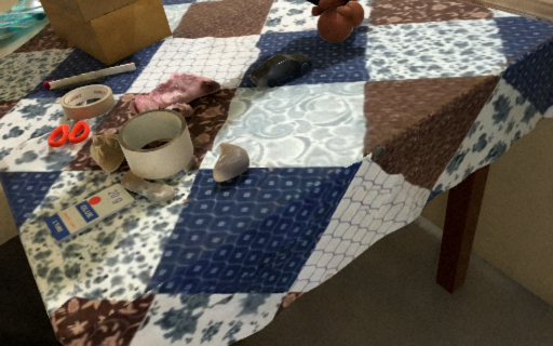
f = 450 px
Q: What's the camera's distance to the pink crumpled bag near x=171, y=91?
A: 0.707 meters.
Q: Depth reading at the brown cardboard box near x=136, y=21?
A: 0.871 meters.
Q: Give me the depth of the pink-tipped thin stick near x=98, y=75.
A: 0.832 meters.
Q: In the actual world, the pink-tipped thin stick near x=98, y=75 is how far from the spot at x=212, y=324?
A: 0.524 meters.
